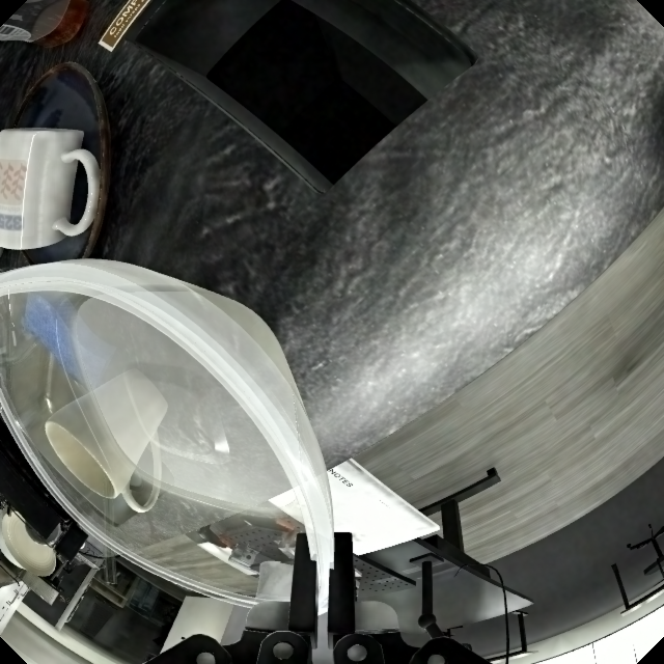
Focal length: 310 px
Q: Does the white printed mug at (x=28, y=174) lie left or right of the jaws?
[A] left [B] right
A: [A] left
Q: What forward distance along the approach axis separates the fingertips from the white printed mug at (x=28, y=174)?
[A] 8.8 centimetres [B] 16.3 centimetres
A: [A] 8.8 centimetres
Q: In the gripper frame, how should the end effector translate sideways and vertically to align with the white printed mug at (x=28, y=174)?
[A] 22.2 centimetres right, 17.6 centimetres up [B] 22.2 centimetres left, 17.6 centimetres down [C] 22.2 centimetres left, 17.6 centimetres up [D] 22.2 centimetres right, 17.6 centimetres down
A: [C] 22.2 centimetres left, 17.6 centimetres up
